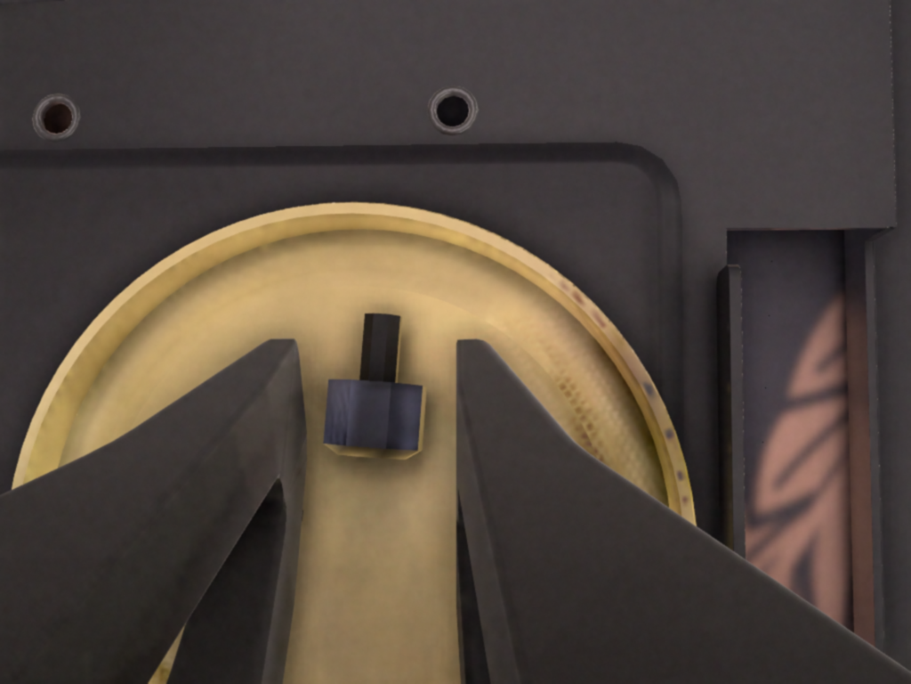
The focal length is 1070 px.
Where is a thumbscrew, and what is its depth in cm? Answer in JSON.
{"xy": [388, 421], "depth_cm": 10.5}
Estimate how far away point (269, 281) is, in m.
0.12
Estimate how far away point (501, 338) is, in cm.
11.5
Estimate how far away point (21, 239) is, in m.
0.12
